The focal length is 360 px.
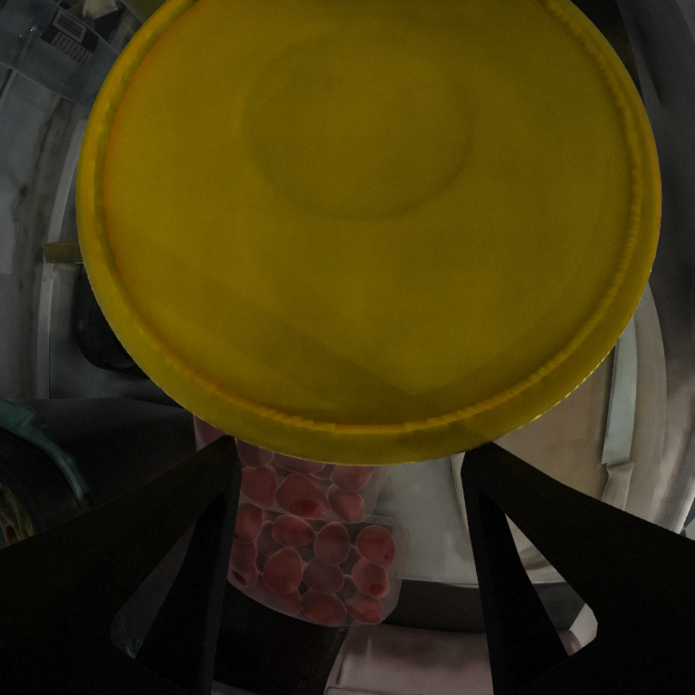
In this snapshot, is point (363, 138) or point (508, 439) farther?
point (508, 439)

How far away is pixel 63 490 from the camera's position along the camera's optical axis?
0.368ft

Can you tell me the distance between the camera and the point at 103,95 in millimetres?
71

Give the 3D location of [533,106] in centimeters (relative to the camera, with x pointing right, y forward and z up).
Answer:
(4.6, 6.7, 6.0)

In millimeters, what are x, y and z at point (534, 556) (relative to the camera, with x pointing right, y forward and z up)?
(186, 284, -208)

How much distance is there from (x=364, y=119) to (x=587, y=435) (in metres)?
0.310

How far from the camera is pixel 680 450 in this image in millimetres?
261

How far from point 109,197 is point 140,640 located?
0.762 feet

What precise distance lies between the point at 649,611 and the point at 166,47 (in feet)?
0.511

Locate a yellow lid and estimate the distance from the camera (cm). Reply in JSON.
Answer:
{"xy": [350, 258], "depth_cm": 7.7}

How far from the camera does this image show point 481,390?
7.8cm

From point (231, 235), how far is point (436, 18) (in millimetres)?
81

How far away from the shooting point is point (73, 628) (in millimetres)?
24

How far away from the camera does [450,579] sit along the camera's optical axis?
11.56 inches

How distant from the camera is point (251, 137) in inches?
2.96

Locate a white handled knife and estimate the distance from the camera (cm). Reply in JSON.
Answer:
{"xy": [621, 483], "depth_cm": 24.5}

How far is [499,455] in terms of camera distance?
71 millimetres

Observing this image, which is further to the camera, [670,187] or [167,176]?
[670,187]
